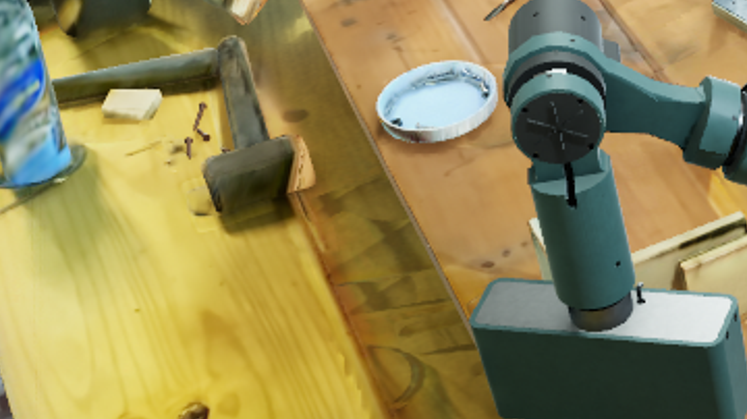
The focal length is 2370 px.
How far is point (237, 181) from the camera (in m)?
2.084
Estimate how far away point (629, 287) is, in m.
1.336
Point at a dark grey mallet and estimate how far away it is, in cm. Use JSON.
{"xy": [241, 181], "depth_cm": 208.5}
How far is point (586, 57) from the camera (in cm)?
129.6
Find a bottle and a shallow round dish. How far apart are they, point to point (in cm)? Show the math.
Bottle: at (21, 102), depth ≈ 214.4 cm
Shallow round dish: at (434, 100), depth ≈ 192.6 cm
Gap across the image ≈ 38.8 cm
Depth gap = 214.4 - 192.6 = 21.8 cm
Total distance = sqrt(gap across the image^2 + depth gap^2) = sqrt(38.8^2 + 21.8^2) = 44.5 cm
